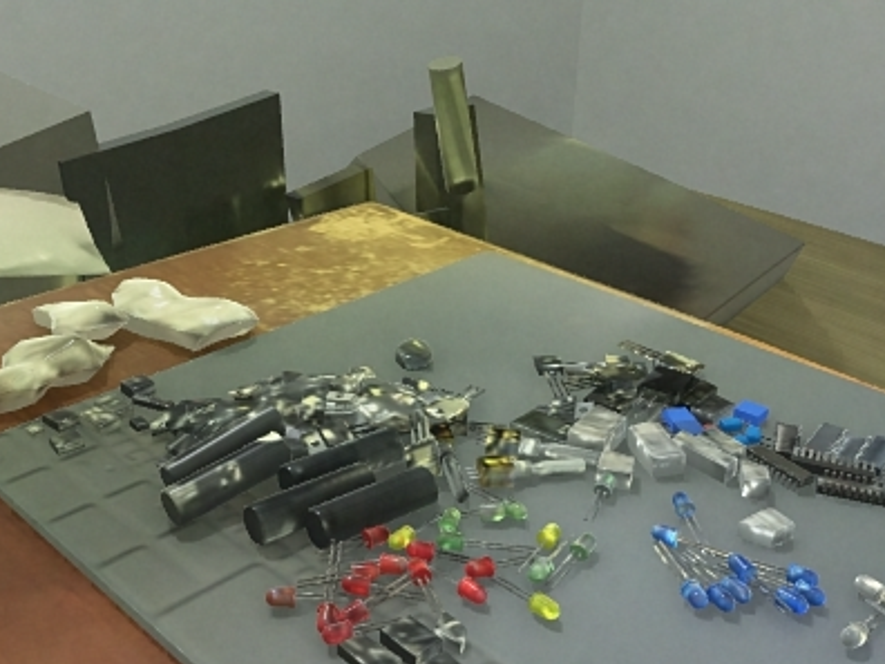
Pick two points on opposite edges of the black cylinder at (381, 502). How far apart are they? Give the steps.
Real size: about 4.8 cm
Edge pixels: (308, 532), (437, 480)
Size in pixels = sqrt((437 - 308)^2 + (532 - 480)^2) = 139 px
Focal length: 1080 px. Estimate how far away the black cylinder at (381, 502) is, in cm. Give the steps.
Depth = focal length * real size / size in pixels = 1080 * 4.8 / 139 = 37.3 cm
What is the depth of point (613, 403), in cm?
42.6
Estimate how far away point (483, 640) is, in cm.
30.8
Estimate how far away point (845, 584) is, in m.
0.331
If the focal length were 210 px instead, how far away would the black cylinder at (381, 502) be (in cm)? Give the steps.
Depth = focal length * real size / size in pixels = 210 * 4.8 / 139 = 7.3 cm
